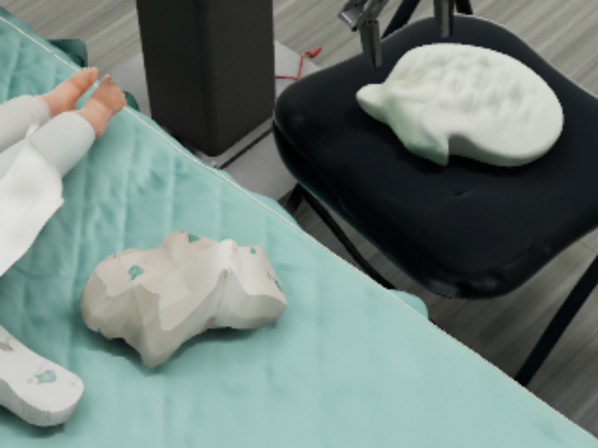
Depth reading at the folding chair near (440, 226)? roughly 5.5 feet
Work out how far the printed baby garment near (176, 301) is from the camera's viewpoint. roughly 4.0 feet
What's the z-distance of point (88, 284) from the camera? roughly 4.1 feet
